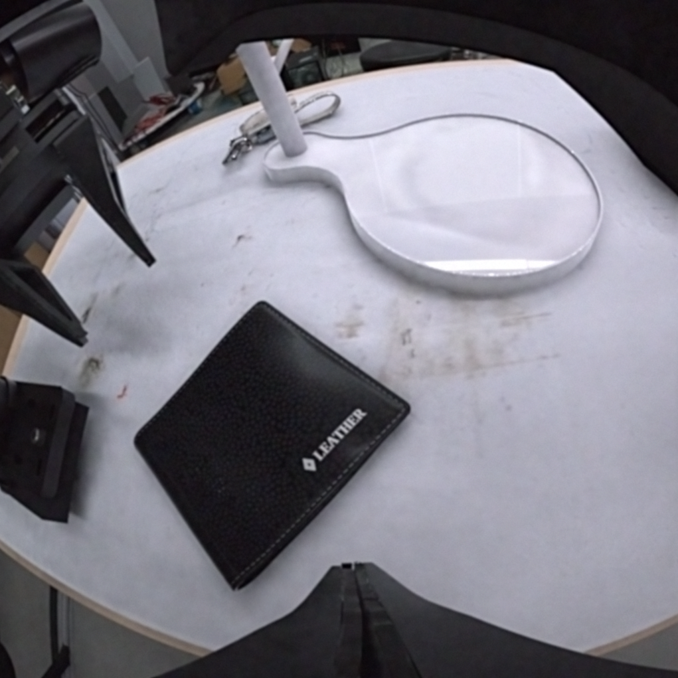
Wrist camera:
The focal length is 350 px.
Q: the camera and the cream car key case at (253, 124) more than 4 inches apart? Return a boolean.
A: True
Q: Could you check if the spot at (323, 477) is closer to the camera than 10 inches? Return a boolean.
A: True
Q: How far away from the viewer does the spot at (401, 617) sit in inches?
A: Approx. 1.4 inches
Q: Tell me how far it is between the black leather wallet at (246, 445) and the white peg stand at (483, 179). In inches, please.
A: Approx. 7.9 inches
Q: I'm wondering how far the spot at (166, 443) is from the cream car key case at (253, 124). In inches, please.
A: Approx. 11.3 inches
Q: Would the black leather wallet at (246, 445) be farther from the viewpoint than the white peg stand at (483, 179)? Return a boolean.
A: False
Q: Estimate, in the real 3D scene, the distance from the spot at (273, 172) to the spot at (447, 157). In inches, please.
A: Approx. 5.1 inches
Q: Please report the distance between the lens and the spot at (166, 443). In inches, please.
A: Approx. 6.2 inches
